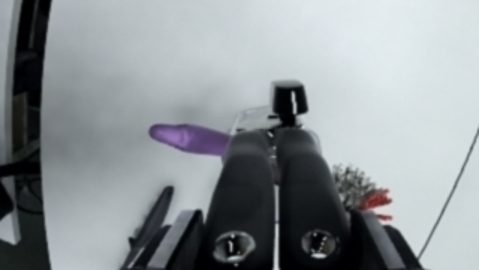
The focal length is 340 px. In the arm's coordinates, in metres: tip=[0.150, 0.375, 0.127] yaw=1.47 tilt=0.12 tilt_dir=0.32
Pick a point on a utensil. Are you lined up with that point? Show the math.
Utensil: pixel (168, 135)
Going straight down, the gripper lands at: (273, 195)
Gap right in the picture ≈ -0.071 m
Gap up in the picture ≈ -0.006 m, after correcting for the viewing angle (in raw pixels, the point is above the landing spot)
Picture right, in the arm's axes = (cos(yaw), sin(yaw)) = (cos(1.47), sin(1.47)) = (0.101, 0.995)
Picture up, in the arm's axes = (-sin(yaw), cos(yaw)) = (-0.995, 0.101)
Move = gap right * picture right + gap up * picture up = -0.071 * (0.101, 0.995) + (-0.006) * (-0.995, 0.101) = (-0.001, -0.071) m
Goal = tip + move = (0.150, 0.375) + (-0.001, -0.071) = (0.149, 0.304) m
Length of the move = sqrt((-0.001)^2 + (-0.071)^2) = 0.071 m
Lined up (within 0.02 m)? 0.071 >= 0.02, so no
